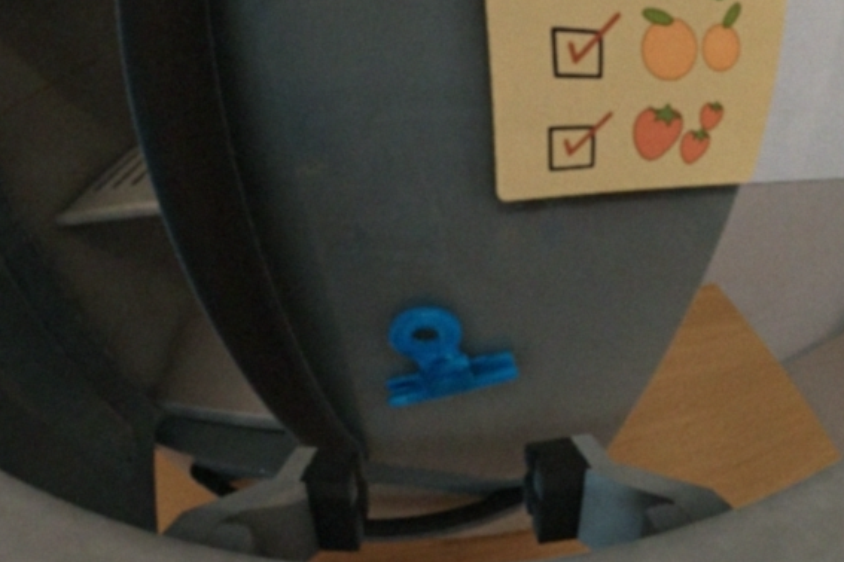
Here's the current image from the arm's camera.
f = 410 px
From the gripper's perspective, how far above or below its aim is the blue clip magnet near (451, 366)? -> 0.008 meters up.
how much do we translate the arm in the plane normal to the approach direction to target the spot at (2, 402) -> 0.192 meters to the left / 0.015 meters down.
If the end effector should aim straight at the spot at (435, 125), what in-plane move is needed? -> 0.002 meters to the left / 0.079 meters up.
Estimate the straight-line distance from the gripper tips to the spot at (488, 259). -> Around 0.061 meters.
